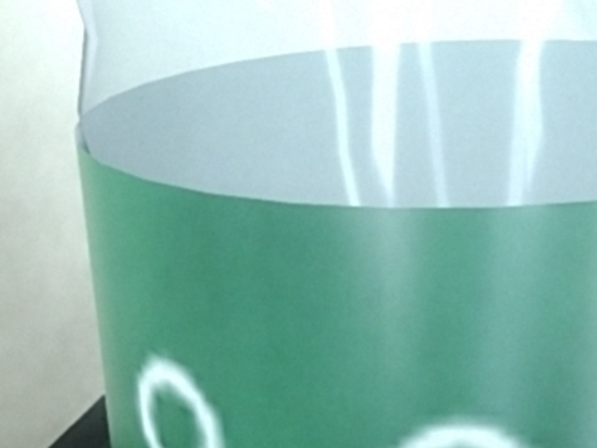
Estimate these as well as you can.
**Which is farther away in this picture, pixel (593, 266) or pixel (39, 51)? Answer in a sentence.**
Pixel (39, 51) is further.

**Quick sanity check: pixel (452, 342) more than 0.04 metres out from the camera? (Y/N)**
Y

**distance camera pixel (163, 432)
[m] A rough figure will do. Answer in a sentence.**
That's 0.09 metres.

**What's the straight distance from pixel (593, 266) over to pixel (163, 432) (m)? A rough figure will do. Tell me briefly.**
Looks like 0.03 metres.

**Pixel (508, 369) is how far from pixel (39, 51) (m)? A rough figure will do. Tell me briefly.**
0.26 metres or so.

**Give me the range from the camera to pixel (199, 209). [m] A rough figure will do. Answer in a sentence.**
It's 0.08 metres away.

